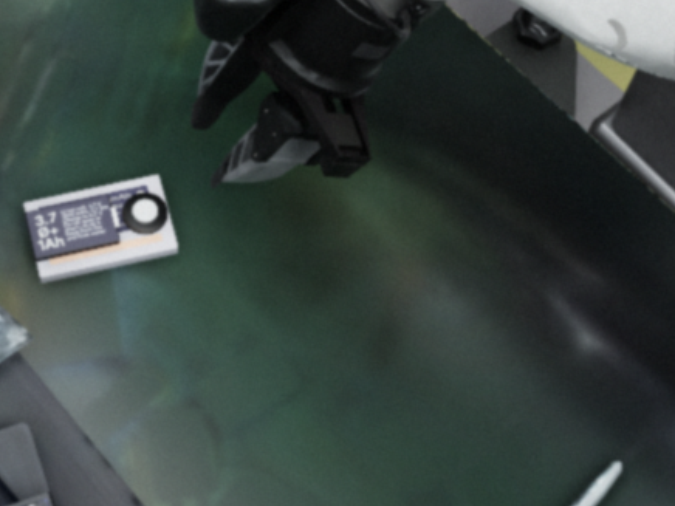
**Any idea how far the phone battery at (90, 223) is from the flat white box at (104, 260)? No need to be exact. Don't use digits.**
One inch

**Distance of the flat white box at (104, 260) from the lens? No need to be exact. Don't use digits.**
Thirty-seven inches

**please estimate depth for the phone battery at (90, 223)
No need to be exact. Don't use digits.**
Thirty-seven inches

